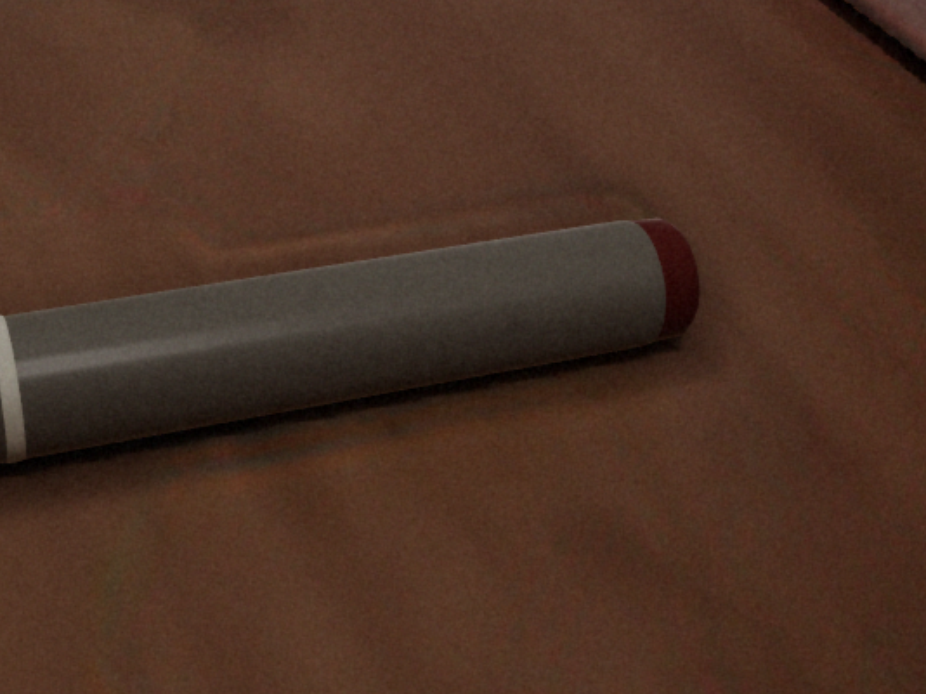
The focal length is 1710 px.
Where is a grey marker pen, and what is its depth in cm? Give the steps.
Location: (143, 342)
Edges: (155, 293), (179, 429)
Span in the image = √((179 − 155)² + (429 − 293)²) = 138 px
Actual span ≈ 1.2 cm
Depth = focal length × actual span ÷ span in the image = 1710 × 1.2 ÷ 138 = 14.9 cm
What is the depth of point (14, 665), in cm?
12.8
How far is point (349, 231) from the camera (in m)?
0.176
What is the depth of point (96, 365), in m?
0.140
